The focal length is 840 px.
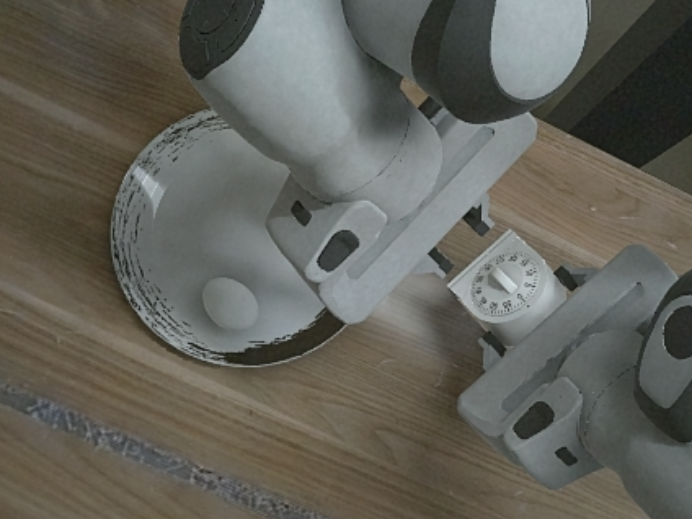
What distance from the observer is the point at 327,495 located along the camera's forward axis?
800 millimetres

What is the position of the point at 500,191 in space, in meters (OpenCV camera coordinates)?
(0.160, -0.070, 0.869)

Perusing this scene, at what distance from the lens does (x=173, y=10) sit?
34.31 inches

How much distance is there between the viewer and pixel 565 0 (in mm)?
401

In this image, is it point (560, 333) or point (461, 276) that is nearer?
point (560, 333)

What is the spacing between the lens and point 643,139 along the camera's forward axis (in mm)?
1320

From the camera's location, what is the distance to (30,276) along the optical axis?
812 millimetres

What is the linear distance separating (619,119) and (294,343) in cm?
74.3

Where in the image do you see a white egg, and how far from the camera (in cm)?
(239, 307), 77.8 cm

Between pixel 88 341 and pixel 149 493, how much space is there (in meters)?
0.152

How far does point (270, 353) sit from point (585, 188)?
0.370 m

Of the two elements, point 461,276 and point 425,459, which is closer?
point 461,276

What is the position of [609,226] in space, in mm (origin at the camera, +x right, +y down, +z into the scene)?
(277, -35, 873)

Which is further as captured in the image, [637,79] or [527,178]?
[637,79]

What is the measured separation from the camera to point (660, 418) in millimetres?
498

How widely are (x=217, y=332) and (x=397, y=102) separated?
377 millimetres

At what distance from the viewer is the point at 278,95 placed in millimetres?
444

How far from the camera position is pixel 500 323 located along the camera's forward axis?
70.5 centimetres
